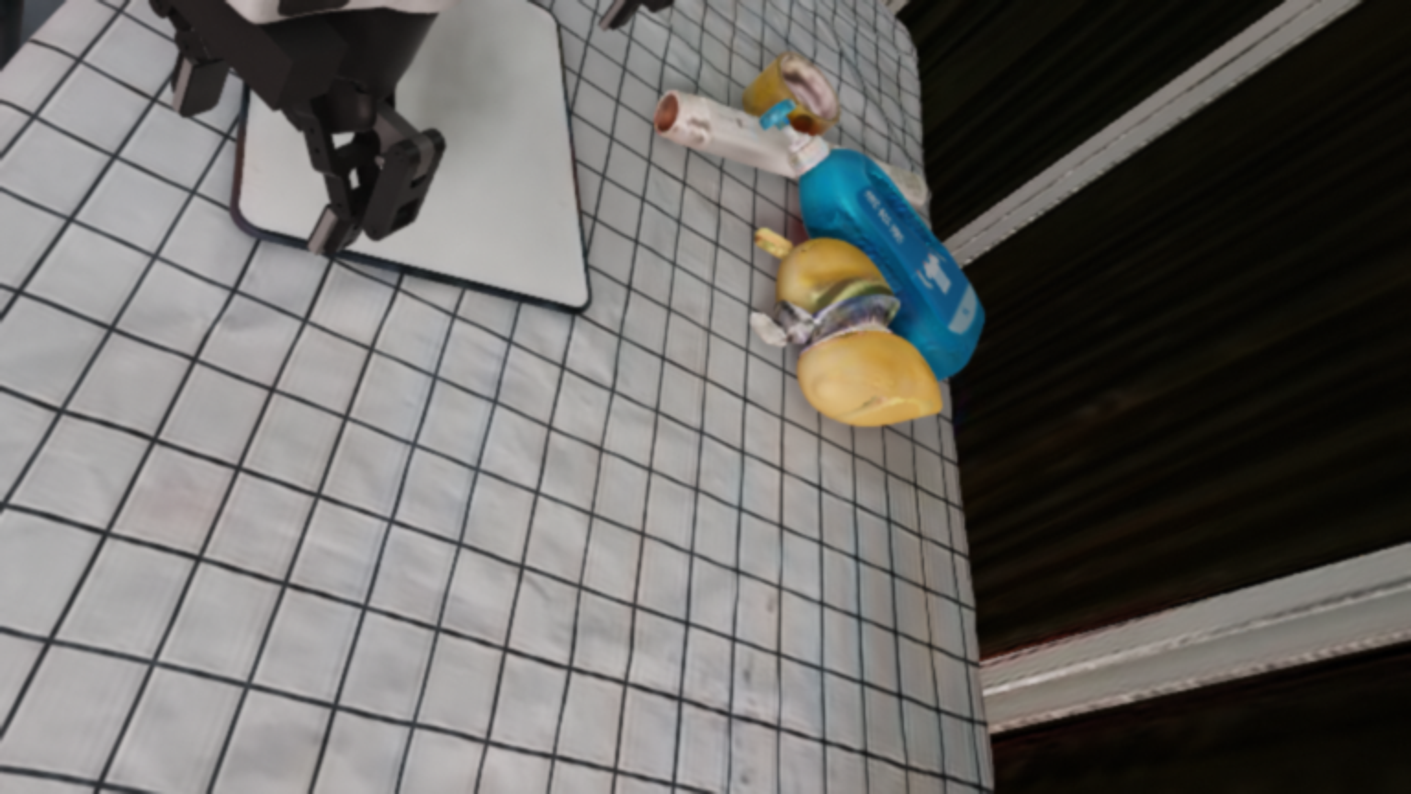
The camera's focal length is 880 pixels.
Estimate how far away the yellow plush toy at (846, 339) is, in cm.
72.3
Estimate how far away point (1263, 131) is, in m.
0.796
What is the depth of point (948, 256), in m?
0.844
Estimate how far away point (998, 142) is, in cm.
108.1
